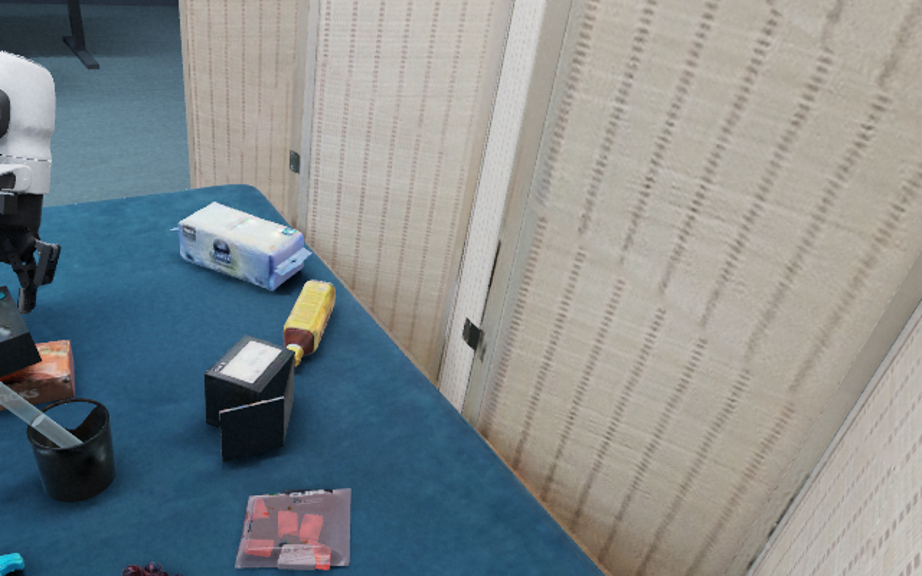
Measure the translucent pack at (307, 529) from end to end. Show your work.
Real span ≈ 13.3 cm
Edge pixels: (242, 529), (350, 529)
Apparent span = 350 − 242 = 108 px
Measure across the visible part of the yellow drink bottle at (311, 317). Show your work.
Real span ≈ 6.5 cm
Edge pixels: (292, 309), (326, 323)
Apparent span = √((326 − 292)² + (323 − 309)²) = 37 px
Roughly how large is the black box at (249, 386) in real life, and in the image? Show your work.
Real span ≈ 17.5 cm
Edge pixels: (249, 335), (249, 454)
Apparent span = 454 − 335 = 119 px
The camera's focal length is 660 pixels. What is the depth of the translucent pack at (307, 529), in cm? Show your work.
Depth = focal length × real span ÷ apparent span = 660 × 13.3 ÷ 108 = 81.3 cm
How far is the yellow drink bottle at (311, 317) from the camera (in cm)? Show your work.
Depth = focal length × real span ÷ apparent span = 660 × 6.5 ÷ 37 = 115.9 cm
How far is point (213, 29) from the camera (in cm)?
161.6
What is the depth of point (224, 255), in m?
1.25
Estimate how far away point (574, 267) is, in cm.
92.7
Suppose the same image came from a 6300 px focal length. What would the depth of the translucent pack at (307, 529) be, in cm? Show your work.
Depth = focal length × real span ÷ apparent span = 6300 × 13.3 ÷ 108 = 775.8 cm
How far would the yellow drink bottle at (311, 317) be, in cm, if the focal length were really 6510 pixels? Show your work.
Depth = focal length × real span ÷ apparent span = 6510 × 6.5 ÷ 37 = 1143.6 cm
